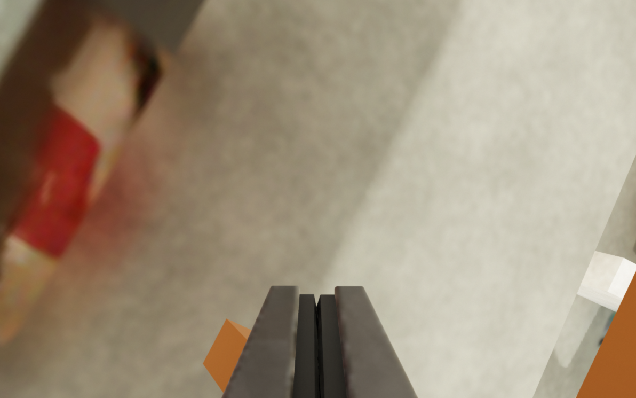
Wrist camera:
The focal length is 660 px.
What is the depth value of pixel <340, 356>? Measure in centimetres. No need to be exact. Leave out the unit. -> 7
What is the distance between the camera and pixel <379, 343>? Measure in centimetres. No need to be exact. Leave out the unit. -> 7
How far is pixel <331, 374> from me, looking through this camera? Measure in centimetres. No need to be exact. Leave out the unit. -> 6
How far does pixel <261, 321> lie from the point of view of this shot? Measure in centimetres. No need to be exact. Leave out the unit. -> 8
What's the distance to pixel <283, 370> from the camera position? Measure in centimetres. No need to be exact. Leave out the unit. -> 6
